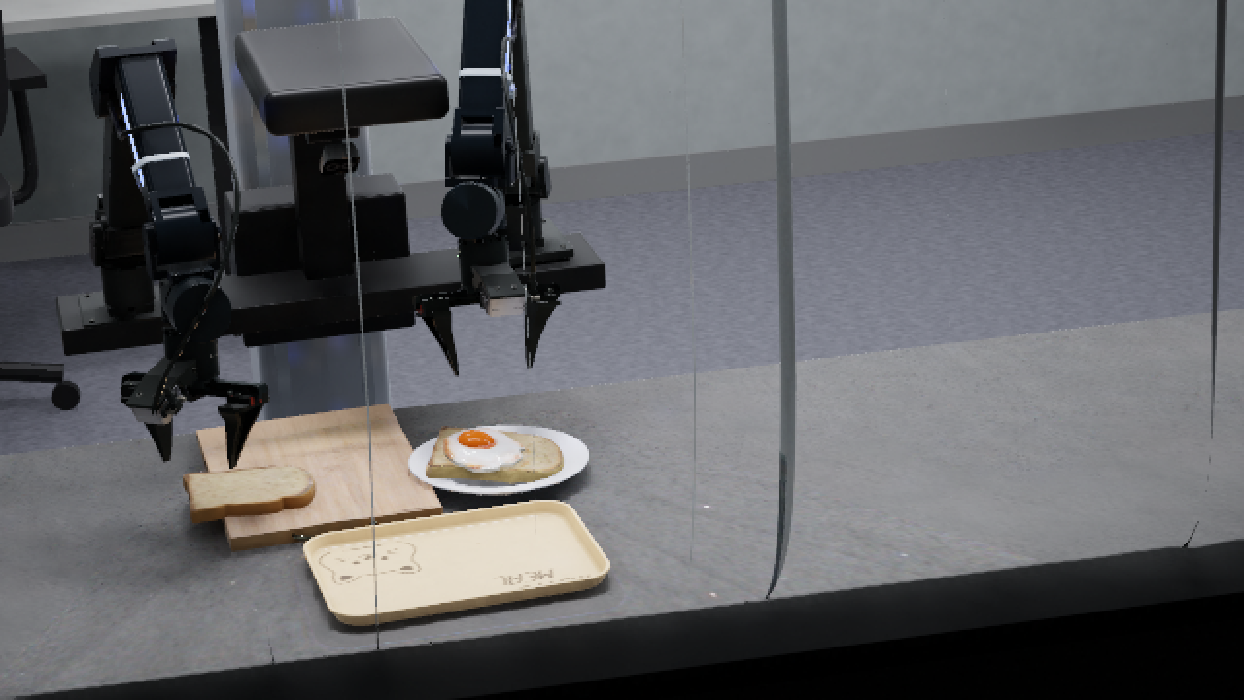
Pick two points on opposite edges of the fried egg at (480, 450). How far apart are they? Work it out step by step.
Physical size ≈ 9.1 cm
Edges: (443, 450), (524, 450)
Size in the image = 524 - 443 = 81 px
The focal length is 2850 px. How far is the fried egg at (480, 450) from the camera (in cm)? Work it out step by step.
Distance from the camera = focal length · physical size / size in the image = 2850 · 9.1 / 81 = 320.2 cm
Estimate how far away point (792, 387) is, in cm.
277.5
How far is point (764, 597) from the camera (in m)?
2.89
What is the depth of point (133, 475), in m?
3.28
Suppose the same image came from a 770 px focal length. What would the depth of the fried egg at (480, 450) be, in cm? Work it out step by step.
Distance from the camera = focal length · physical size / size in the image = 770 · 9.1 / 81 = 86.5 cm
